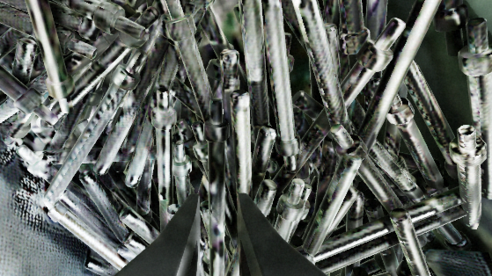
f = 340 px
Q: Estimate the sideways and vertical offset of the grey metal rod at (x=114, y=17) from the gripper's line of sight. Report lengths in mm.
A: left: 29 millimetres, then up: 61 millimetres
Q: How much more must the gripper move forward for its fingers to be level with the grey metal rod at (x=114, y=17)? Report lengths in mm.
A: 11 millimetres
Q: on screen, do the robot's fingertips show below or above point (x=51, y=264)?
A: above
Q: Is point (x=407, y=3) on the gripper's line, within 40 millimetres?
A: no
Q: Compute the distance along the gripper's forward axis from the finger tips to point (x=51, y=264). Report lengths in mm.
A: 6 millimetres
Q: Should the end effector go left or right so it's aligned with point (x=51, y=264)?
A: left
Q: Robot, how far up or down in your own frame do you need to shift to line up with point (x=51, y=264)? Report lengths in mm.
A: down: 34 millimetres
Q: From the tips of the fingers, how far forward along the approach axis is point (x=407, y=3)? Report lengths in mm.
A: 31 millimetres
